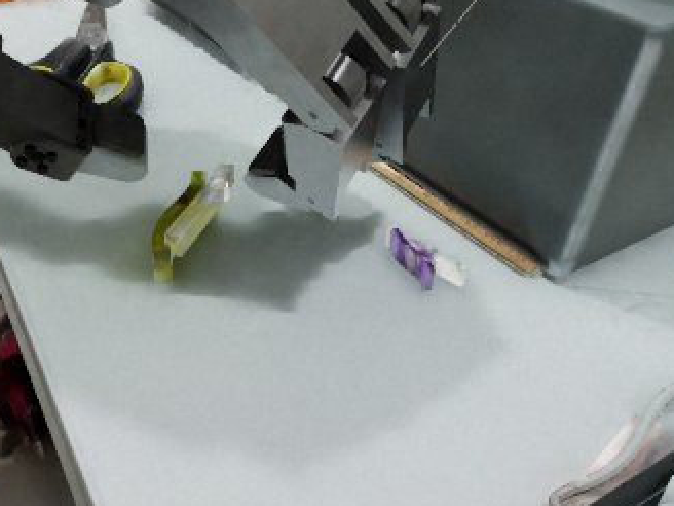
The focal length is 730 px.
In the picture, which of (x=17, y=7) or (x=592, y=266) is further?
(x=17, y=7)

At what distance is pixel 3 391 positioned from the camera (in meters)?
1.05

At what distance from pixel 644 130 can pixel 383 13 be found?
10.6cm

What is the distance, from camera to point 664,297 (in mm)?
267

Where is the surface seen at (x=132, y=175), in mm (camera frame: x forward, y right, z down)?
(264, -76, -28)

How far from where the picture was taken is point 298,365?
0.734 feet

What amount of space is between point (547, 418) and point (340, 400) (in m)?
0.06

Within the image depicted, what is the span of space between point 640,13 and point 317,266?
0.437 ft

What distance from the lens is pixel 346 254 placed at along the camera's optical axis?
0.27 m

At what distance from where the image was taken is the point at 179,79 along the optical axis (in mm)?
401

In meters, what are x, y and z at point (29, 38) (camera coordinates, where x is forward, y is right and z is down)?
(0.438, -0.189, -0.132)

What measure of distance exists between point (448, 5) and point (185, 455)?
0.19 metres

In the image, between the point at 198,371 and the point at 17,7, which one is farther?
the point at 17,7

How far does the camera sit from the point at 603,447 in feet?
0.68

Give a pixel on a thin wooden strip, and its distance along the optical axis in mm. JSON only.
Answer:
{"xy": [467, 227], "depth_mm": 293}

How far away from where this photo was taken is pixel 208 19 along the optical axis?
17.8cm

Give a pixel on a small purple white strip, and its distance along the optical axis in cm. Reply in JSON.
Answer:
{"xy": [428, 262], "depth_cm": 25.6}

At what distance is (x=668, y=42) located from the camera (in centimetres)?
22.4
